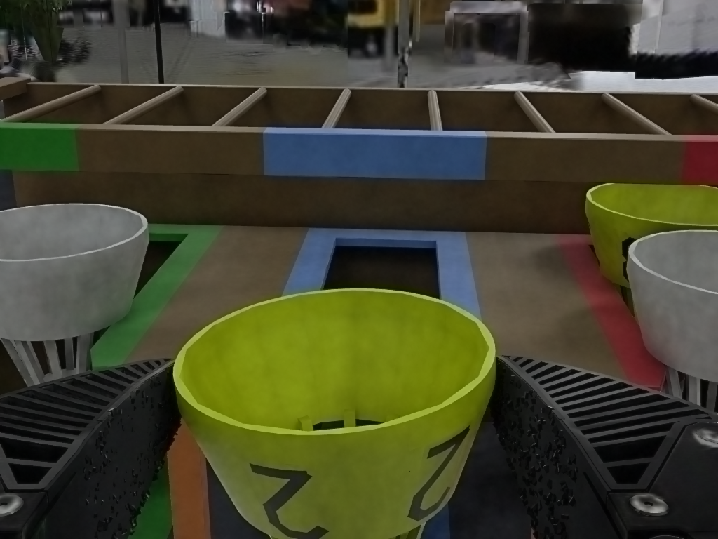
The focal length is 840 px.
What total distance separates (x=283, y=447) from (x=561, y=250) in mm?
241

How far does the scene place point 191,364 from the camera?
180 mm

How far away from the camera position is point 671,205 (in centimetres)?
35.3

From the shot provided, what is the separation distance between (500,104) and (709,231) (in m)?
0.11

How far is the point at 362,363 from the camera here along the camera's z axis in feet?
0.67

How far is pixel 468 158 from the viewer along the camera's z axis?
0.22m

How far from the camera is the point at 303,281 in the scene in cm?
32.2

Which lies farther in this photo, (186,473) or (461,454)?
(186,473)

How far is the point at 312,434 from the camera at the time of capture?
143 millimetres

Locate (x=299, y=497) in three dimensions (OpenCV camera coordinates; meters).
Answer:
(-0.011, 0.041, 0.152)

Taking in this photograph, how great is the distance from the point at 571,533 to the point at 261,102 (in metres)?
0.28

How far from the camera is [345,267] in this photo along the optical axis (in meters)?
0.40

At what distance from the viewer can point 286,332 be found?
0.664 ft

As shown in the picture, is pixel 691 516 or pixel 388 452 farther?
pixel 388 452

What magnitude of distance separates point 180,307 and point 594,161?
152 millimetres

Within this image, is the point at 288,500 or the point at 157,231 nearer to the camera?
the point at 288,500

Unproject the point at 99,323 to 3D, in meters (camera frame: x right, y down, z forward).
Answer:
(-0.086, 0.018, 0.277)
